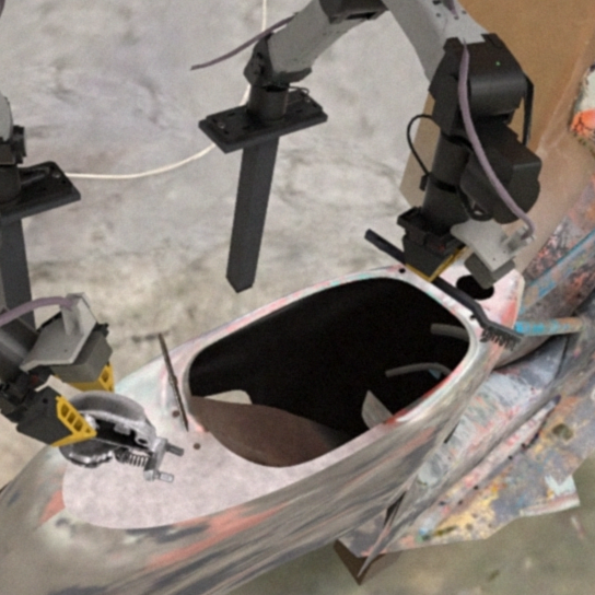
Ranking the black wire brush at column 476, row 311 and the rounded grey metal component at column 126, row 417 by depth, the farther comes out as the black wire brush.
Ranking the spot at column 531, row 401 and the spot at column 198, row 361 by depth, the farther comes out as the spot at column 531, row 401.
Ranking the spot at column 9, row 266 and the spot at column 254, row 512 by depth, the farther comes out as the spot at column 9, row 266.
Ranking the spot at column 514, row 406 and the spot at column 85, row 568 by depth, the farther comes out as the spot at column 514, row 406.
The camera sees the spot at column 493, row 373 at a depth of 150 cm.
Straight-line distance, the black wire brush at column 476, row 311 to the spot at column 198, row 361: 35 cm.
